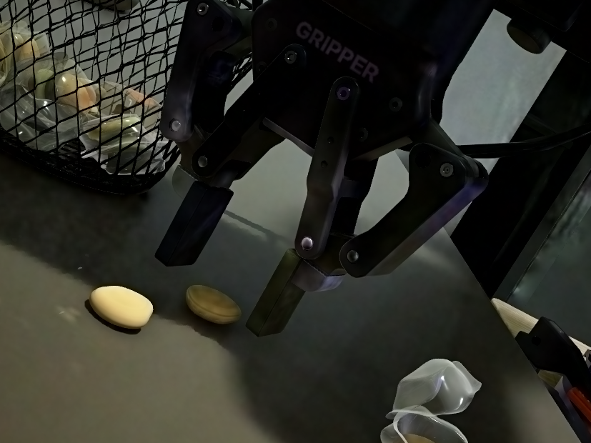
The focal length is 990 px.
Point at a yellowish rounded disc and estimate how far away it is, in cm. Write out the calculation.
Location: (215, 311)
Opposite edges: (186, 292), (239, 318)
Apparent size = √((239 - 186)² + (318 - 292)²) = 59 px
Physical size ≈ 2.4 cm
Depth = focal length · physical size / apparent size = 990 · 2.4 / 59 = 40.3 cm
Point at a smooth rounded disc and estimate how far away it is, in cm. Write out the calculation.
Location: (132, 303)
Opposite edges: (92, 292), (148, 320)
Apparent size = √((148 - 92)² + (320 - 292)²) = 63 px
Physical size ≈ 2.2 cm
Depth = focal length · physical size / apparent size = 990 · 2.2 / 63 = 34.6 cm
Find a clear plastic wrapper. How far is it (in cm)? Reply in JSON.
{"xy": [420, 404], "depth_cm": 36.1}
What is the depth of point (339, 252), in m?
0.37
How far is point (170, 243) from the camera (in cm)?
40.3
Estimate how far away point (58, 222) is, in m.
0.41
